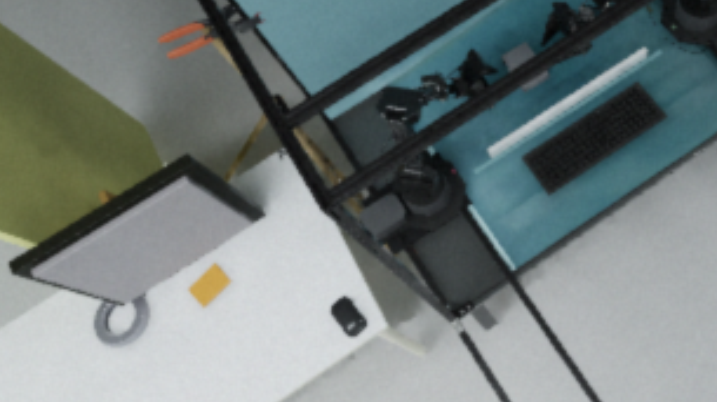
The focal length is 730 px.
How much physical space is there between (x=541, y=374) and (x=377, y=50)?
1261mm

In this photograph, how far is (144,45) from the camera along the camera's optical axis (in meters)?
3.434

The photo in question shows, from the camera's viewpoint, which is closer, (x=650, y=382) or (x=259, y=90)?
(x=259, y=90)

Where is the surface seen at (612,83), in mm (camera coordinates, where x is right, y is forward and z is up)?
(725, 1978, 333)

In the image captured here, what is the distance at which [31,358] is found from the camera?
2254 mm

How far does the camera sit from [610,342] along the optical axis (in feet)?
8.107

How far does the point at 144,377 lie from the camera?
213.9cm

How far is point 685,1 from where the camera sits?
187.9 centimetres

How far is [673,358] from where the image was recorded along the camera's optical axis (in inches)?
94.22

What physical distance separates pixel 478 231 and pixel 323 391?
3.457 ft

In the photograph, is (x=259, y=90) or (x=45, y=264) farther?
(x=45, y=264)

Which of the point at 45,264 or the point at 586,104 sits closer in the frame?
the point at 45,264

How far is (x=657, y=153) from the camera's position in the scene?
1883mm

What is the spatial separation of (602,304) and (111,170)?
5.741 feet

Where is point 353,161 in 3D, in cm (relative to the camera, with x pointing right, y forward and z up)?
(-0.6, 212.9, 11.7)

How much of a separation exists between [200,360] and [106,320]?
313mm

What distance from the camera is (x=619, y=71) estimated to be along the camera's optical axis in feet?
6.421
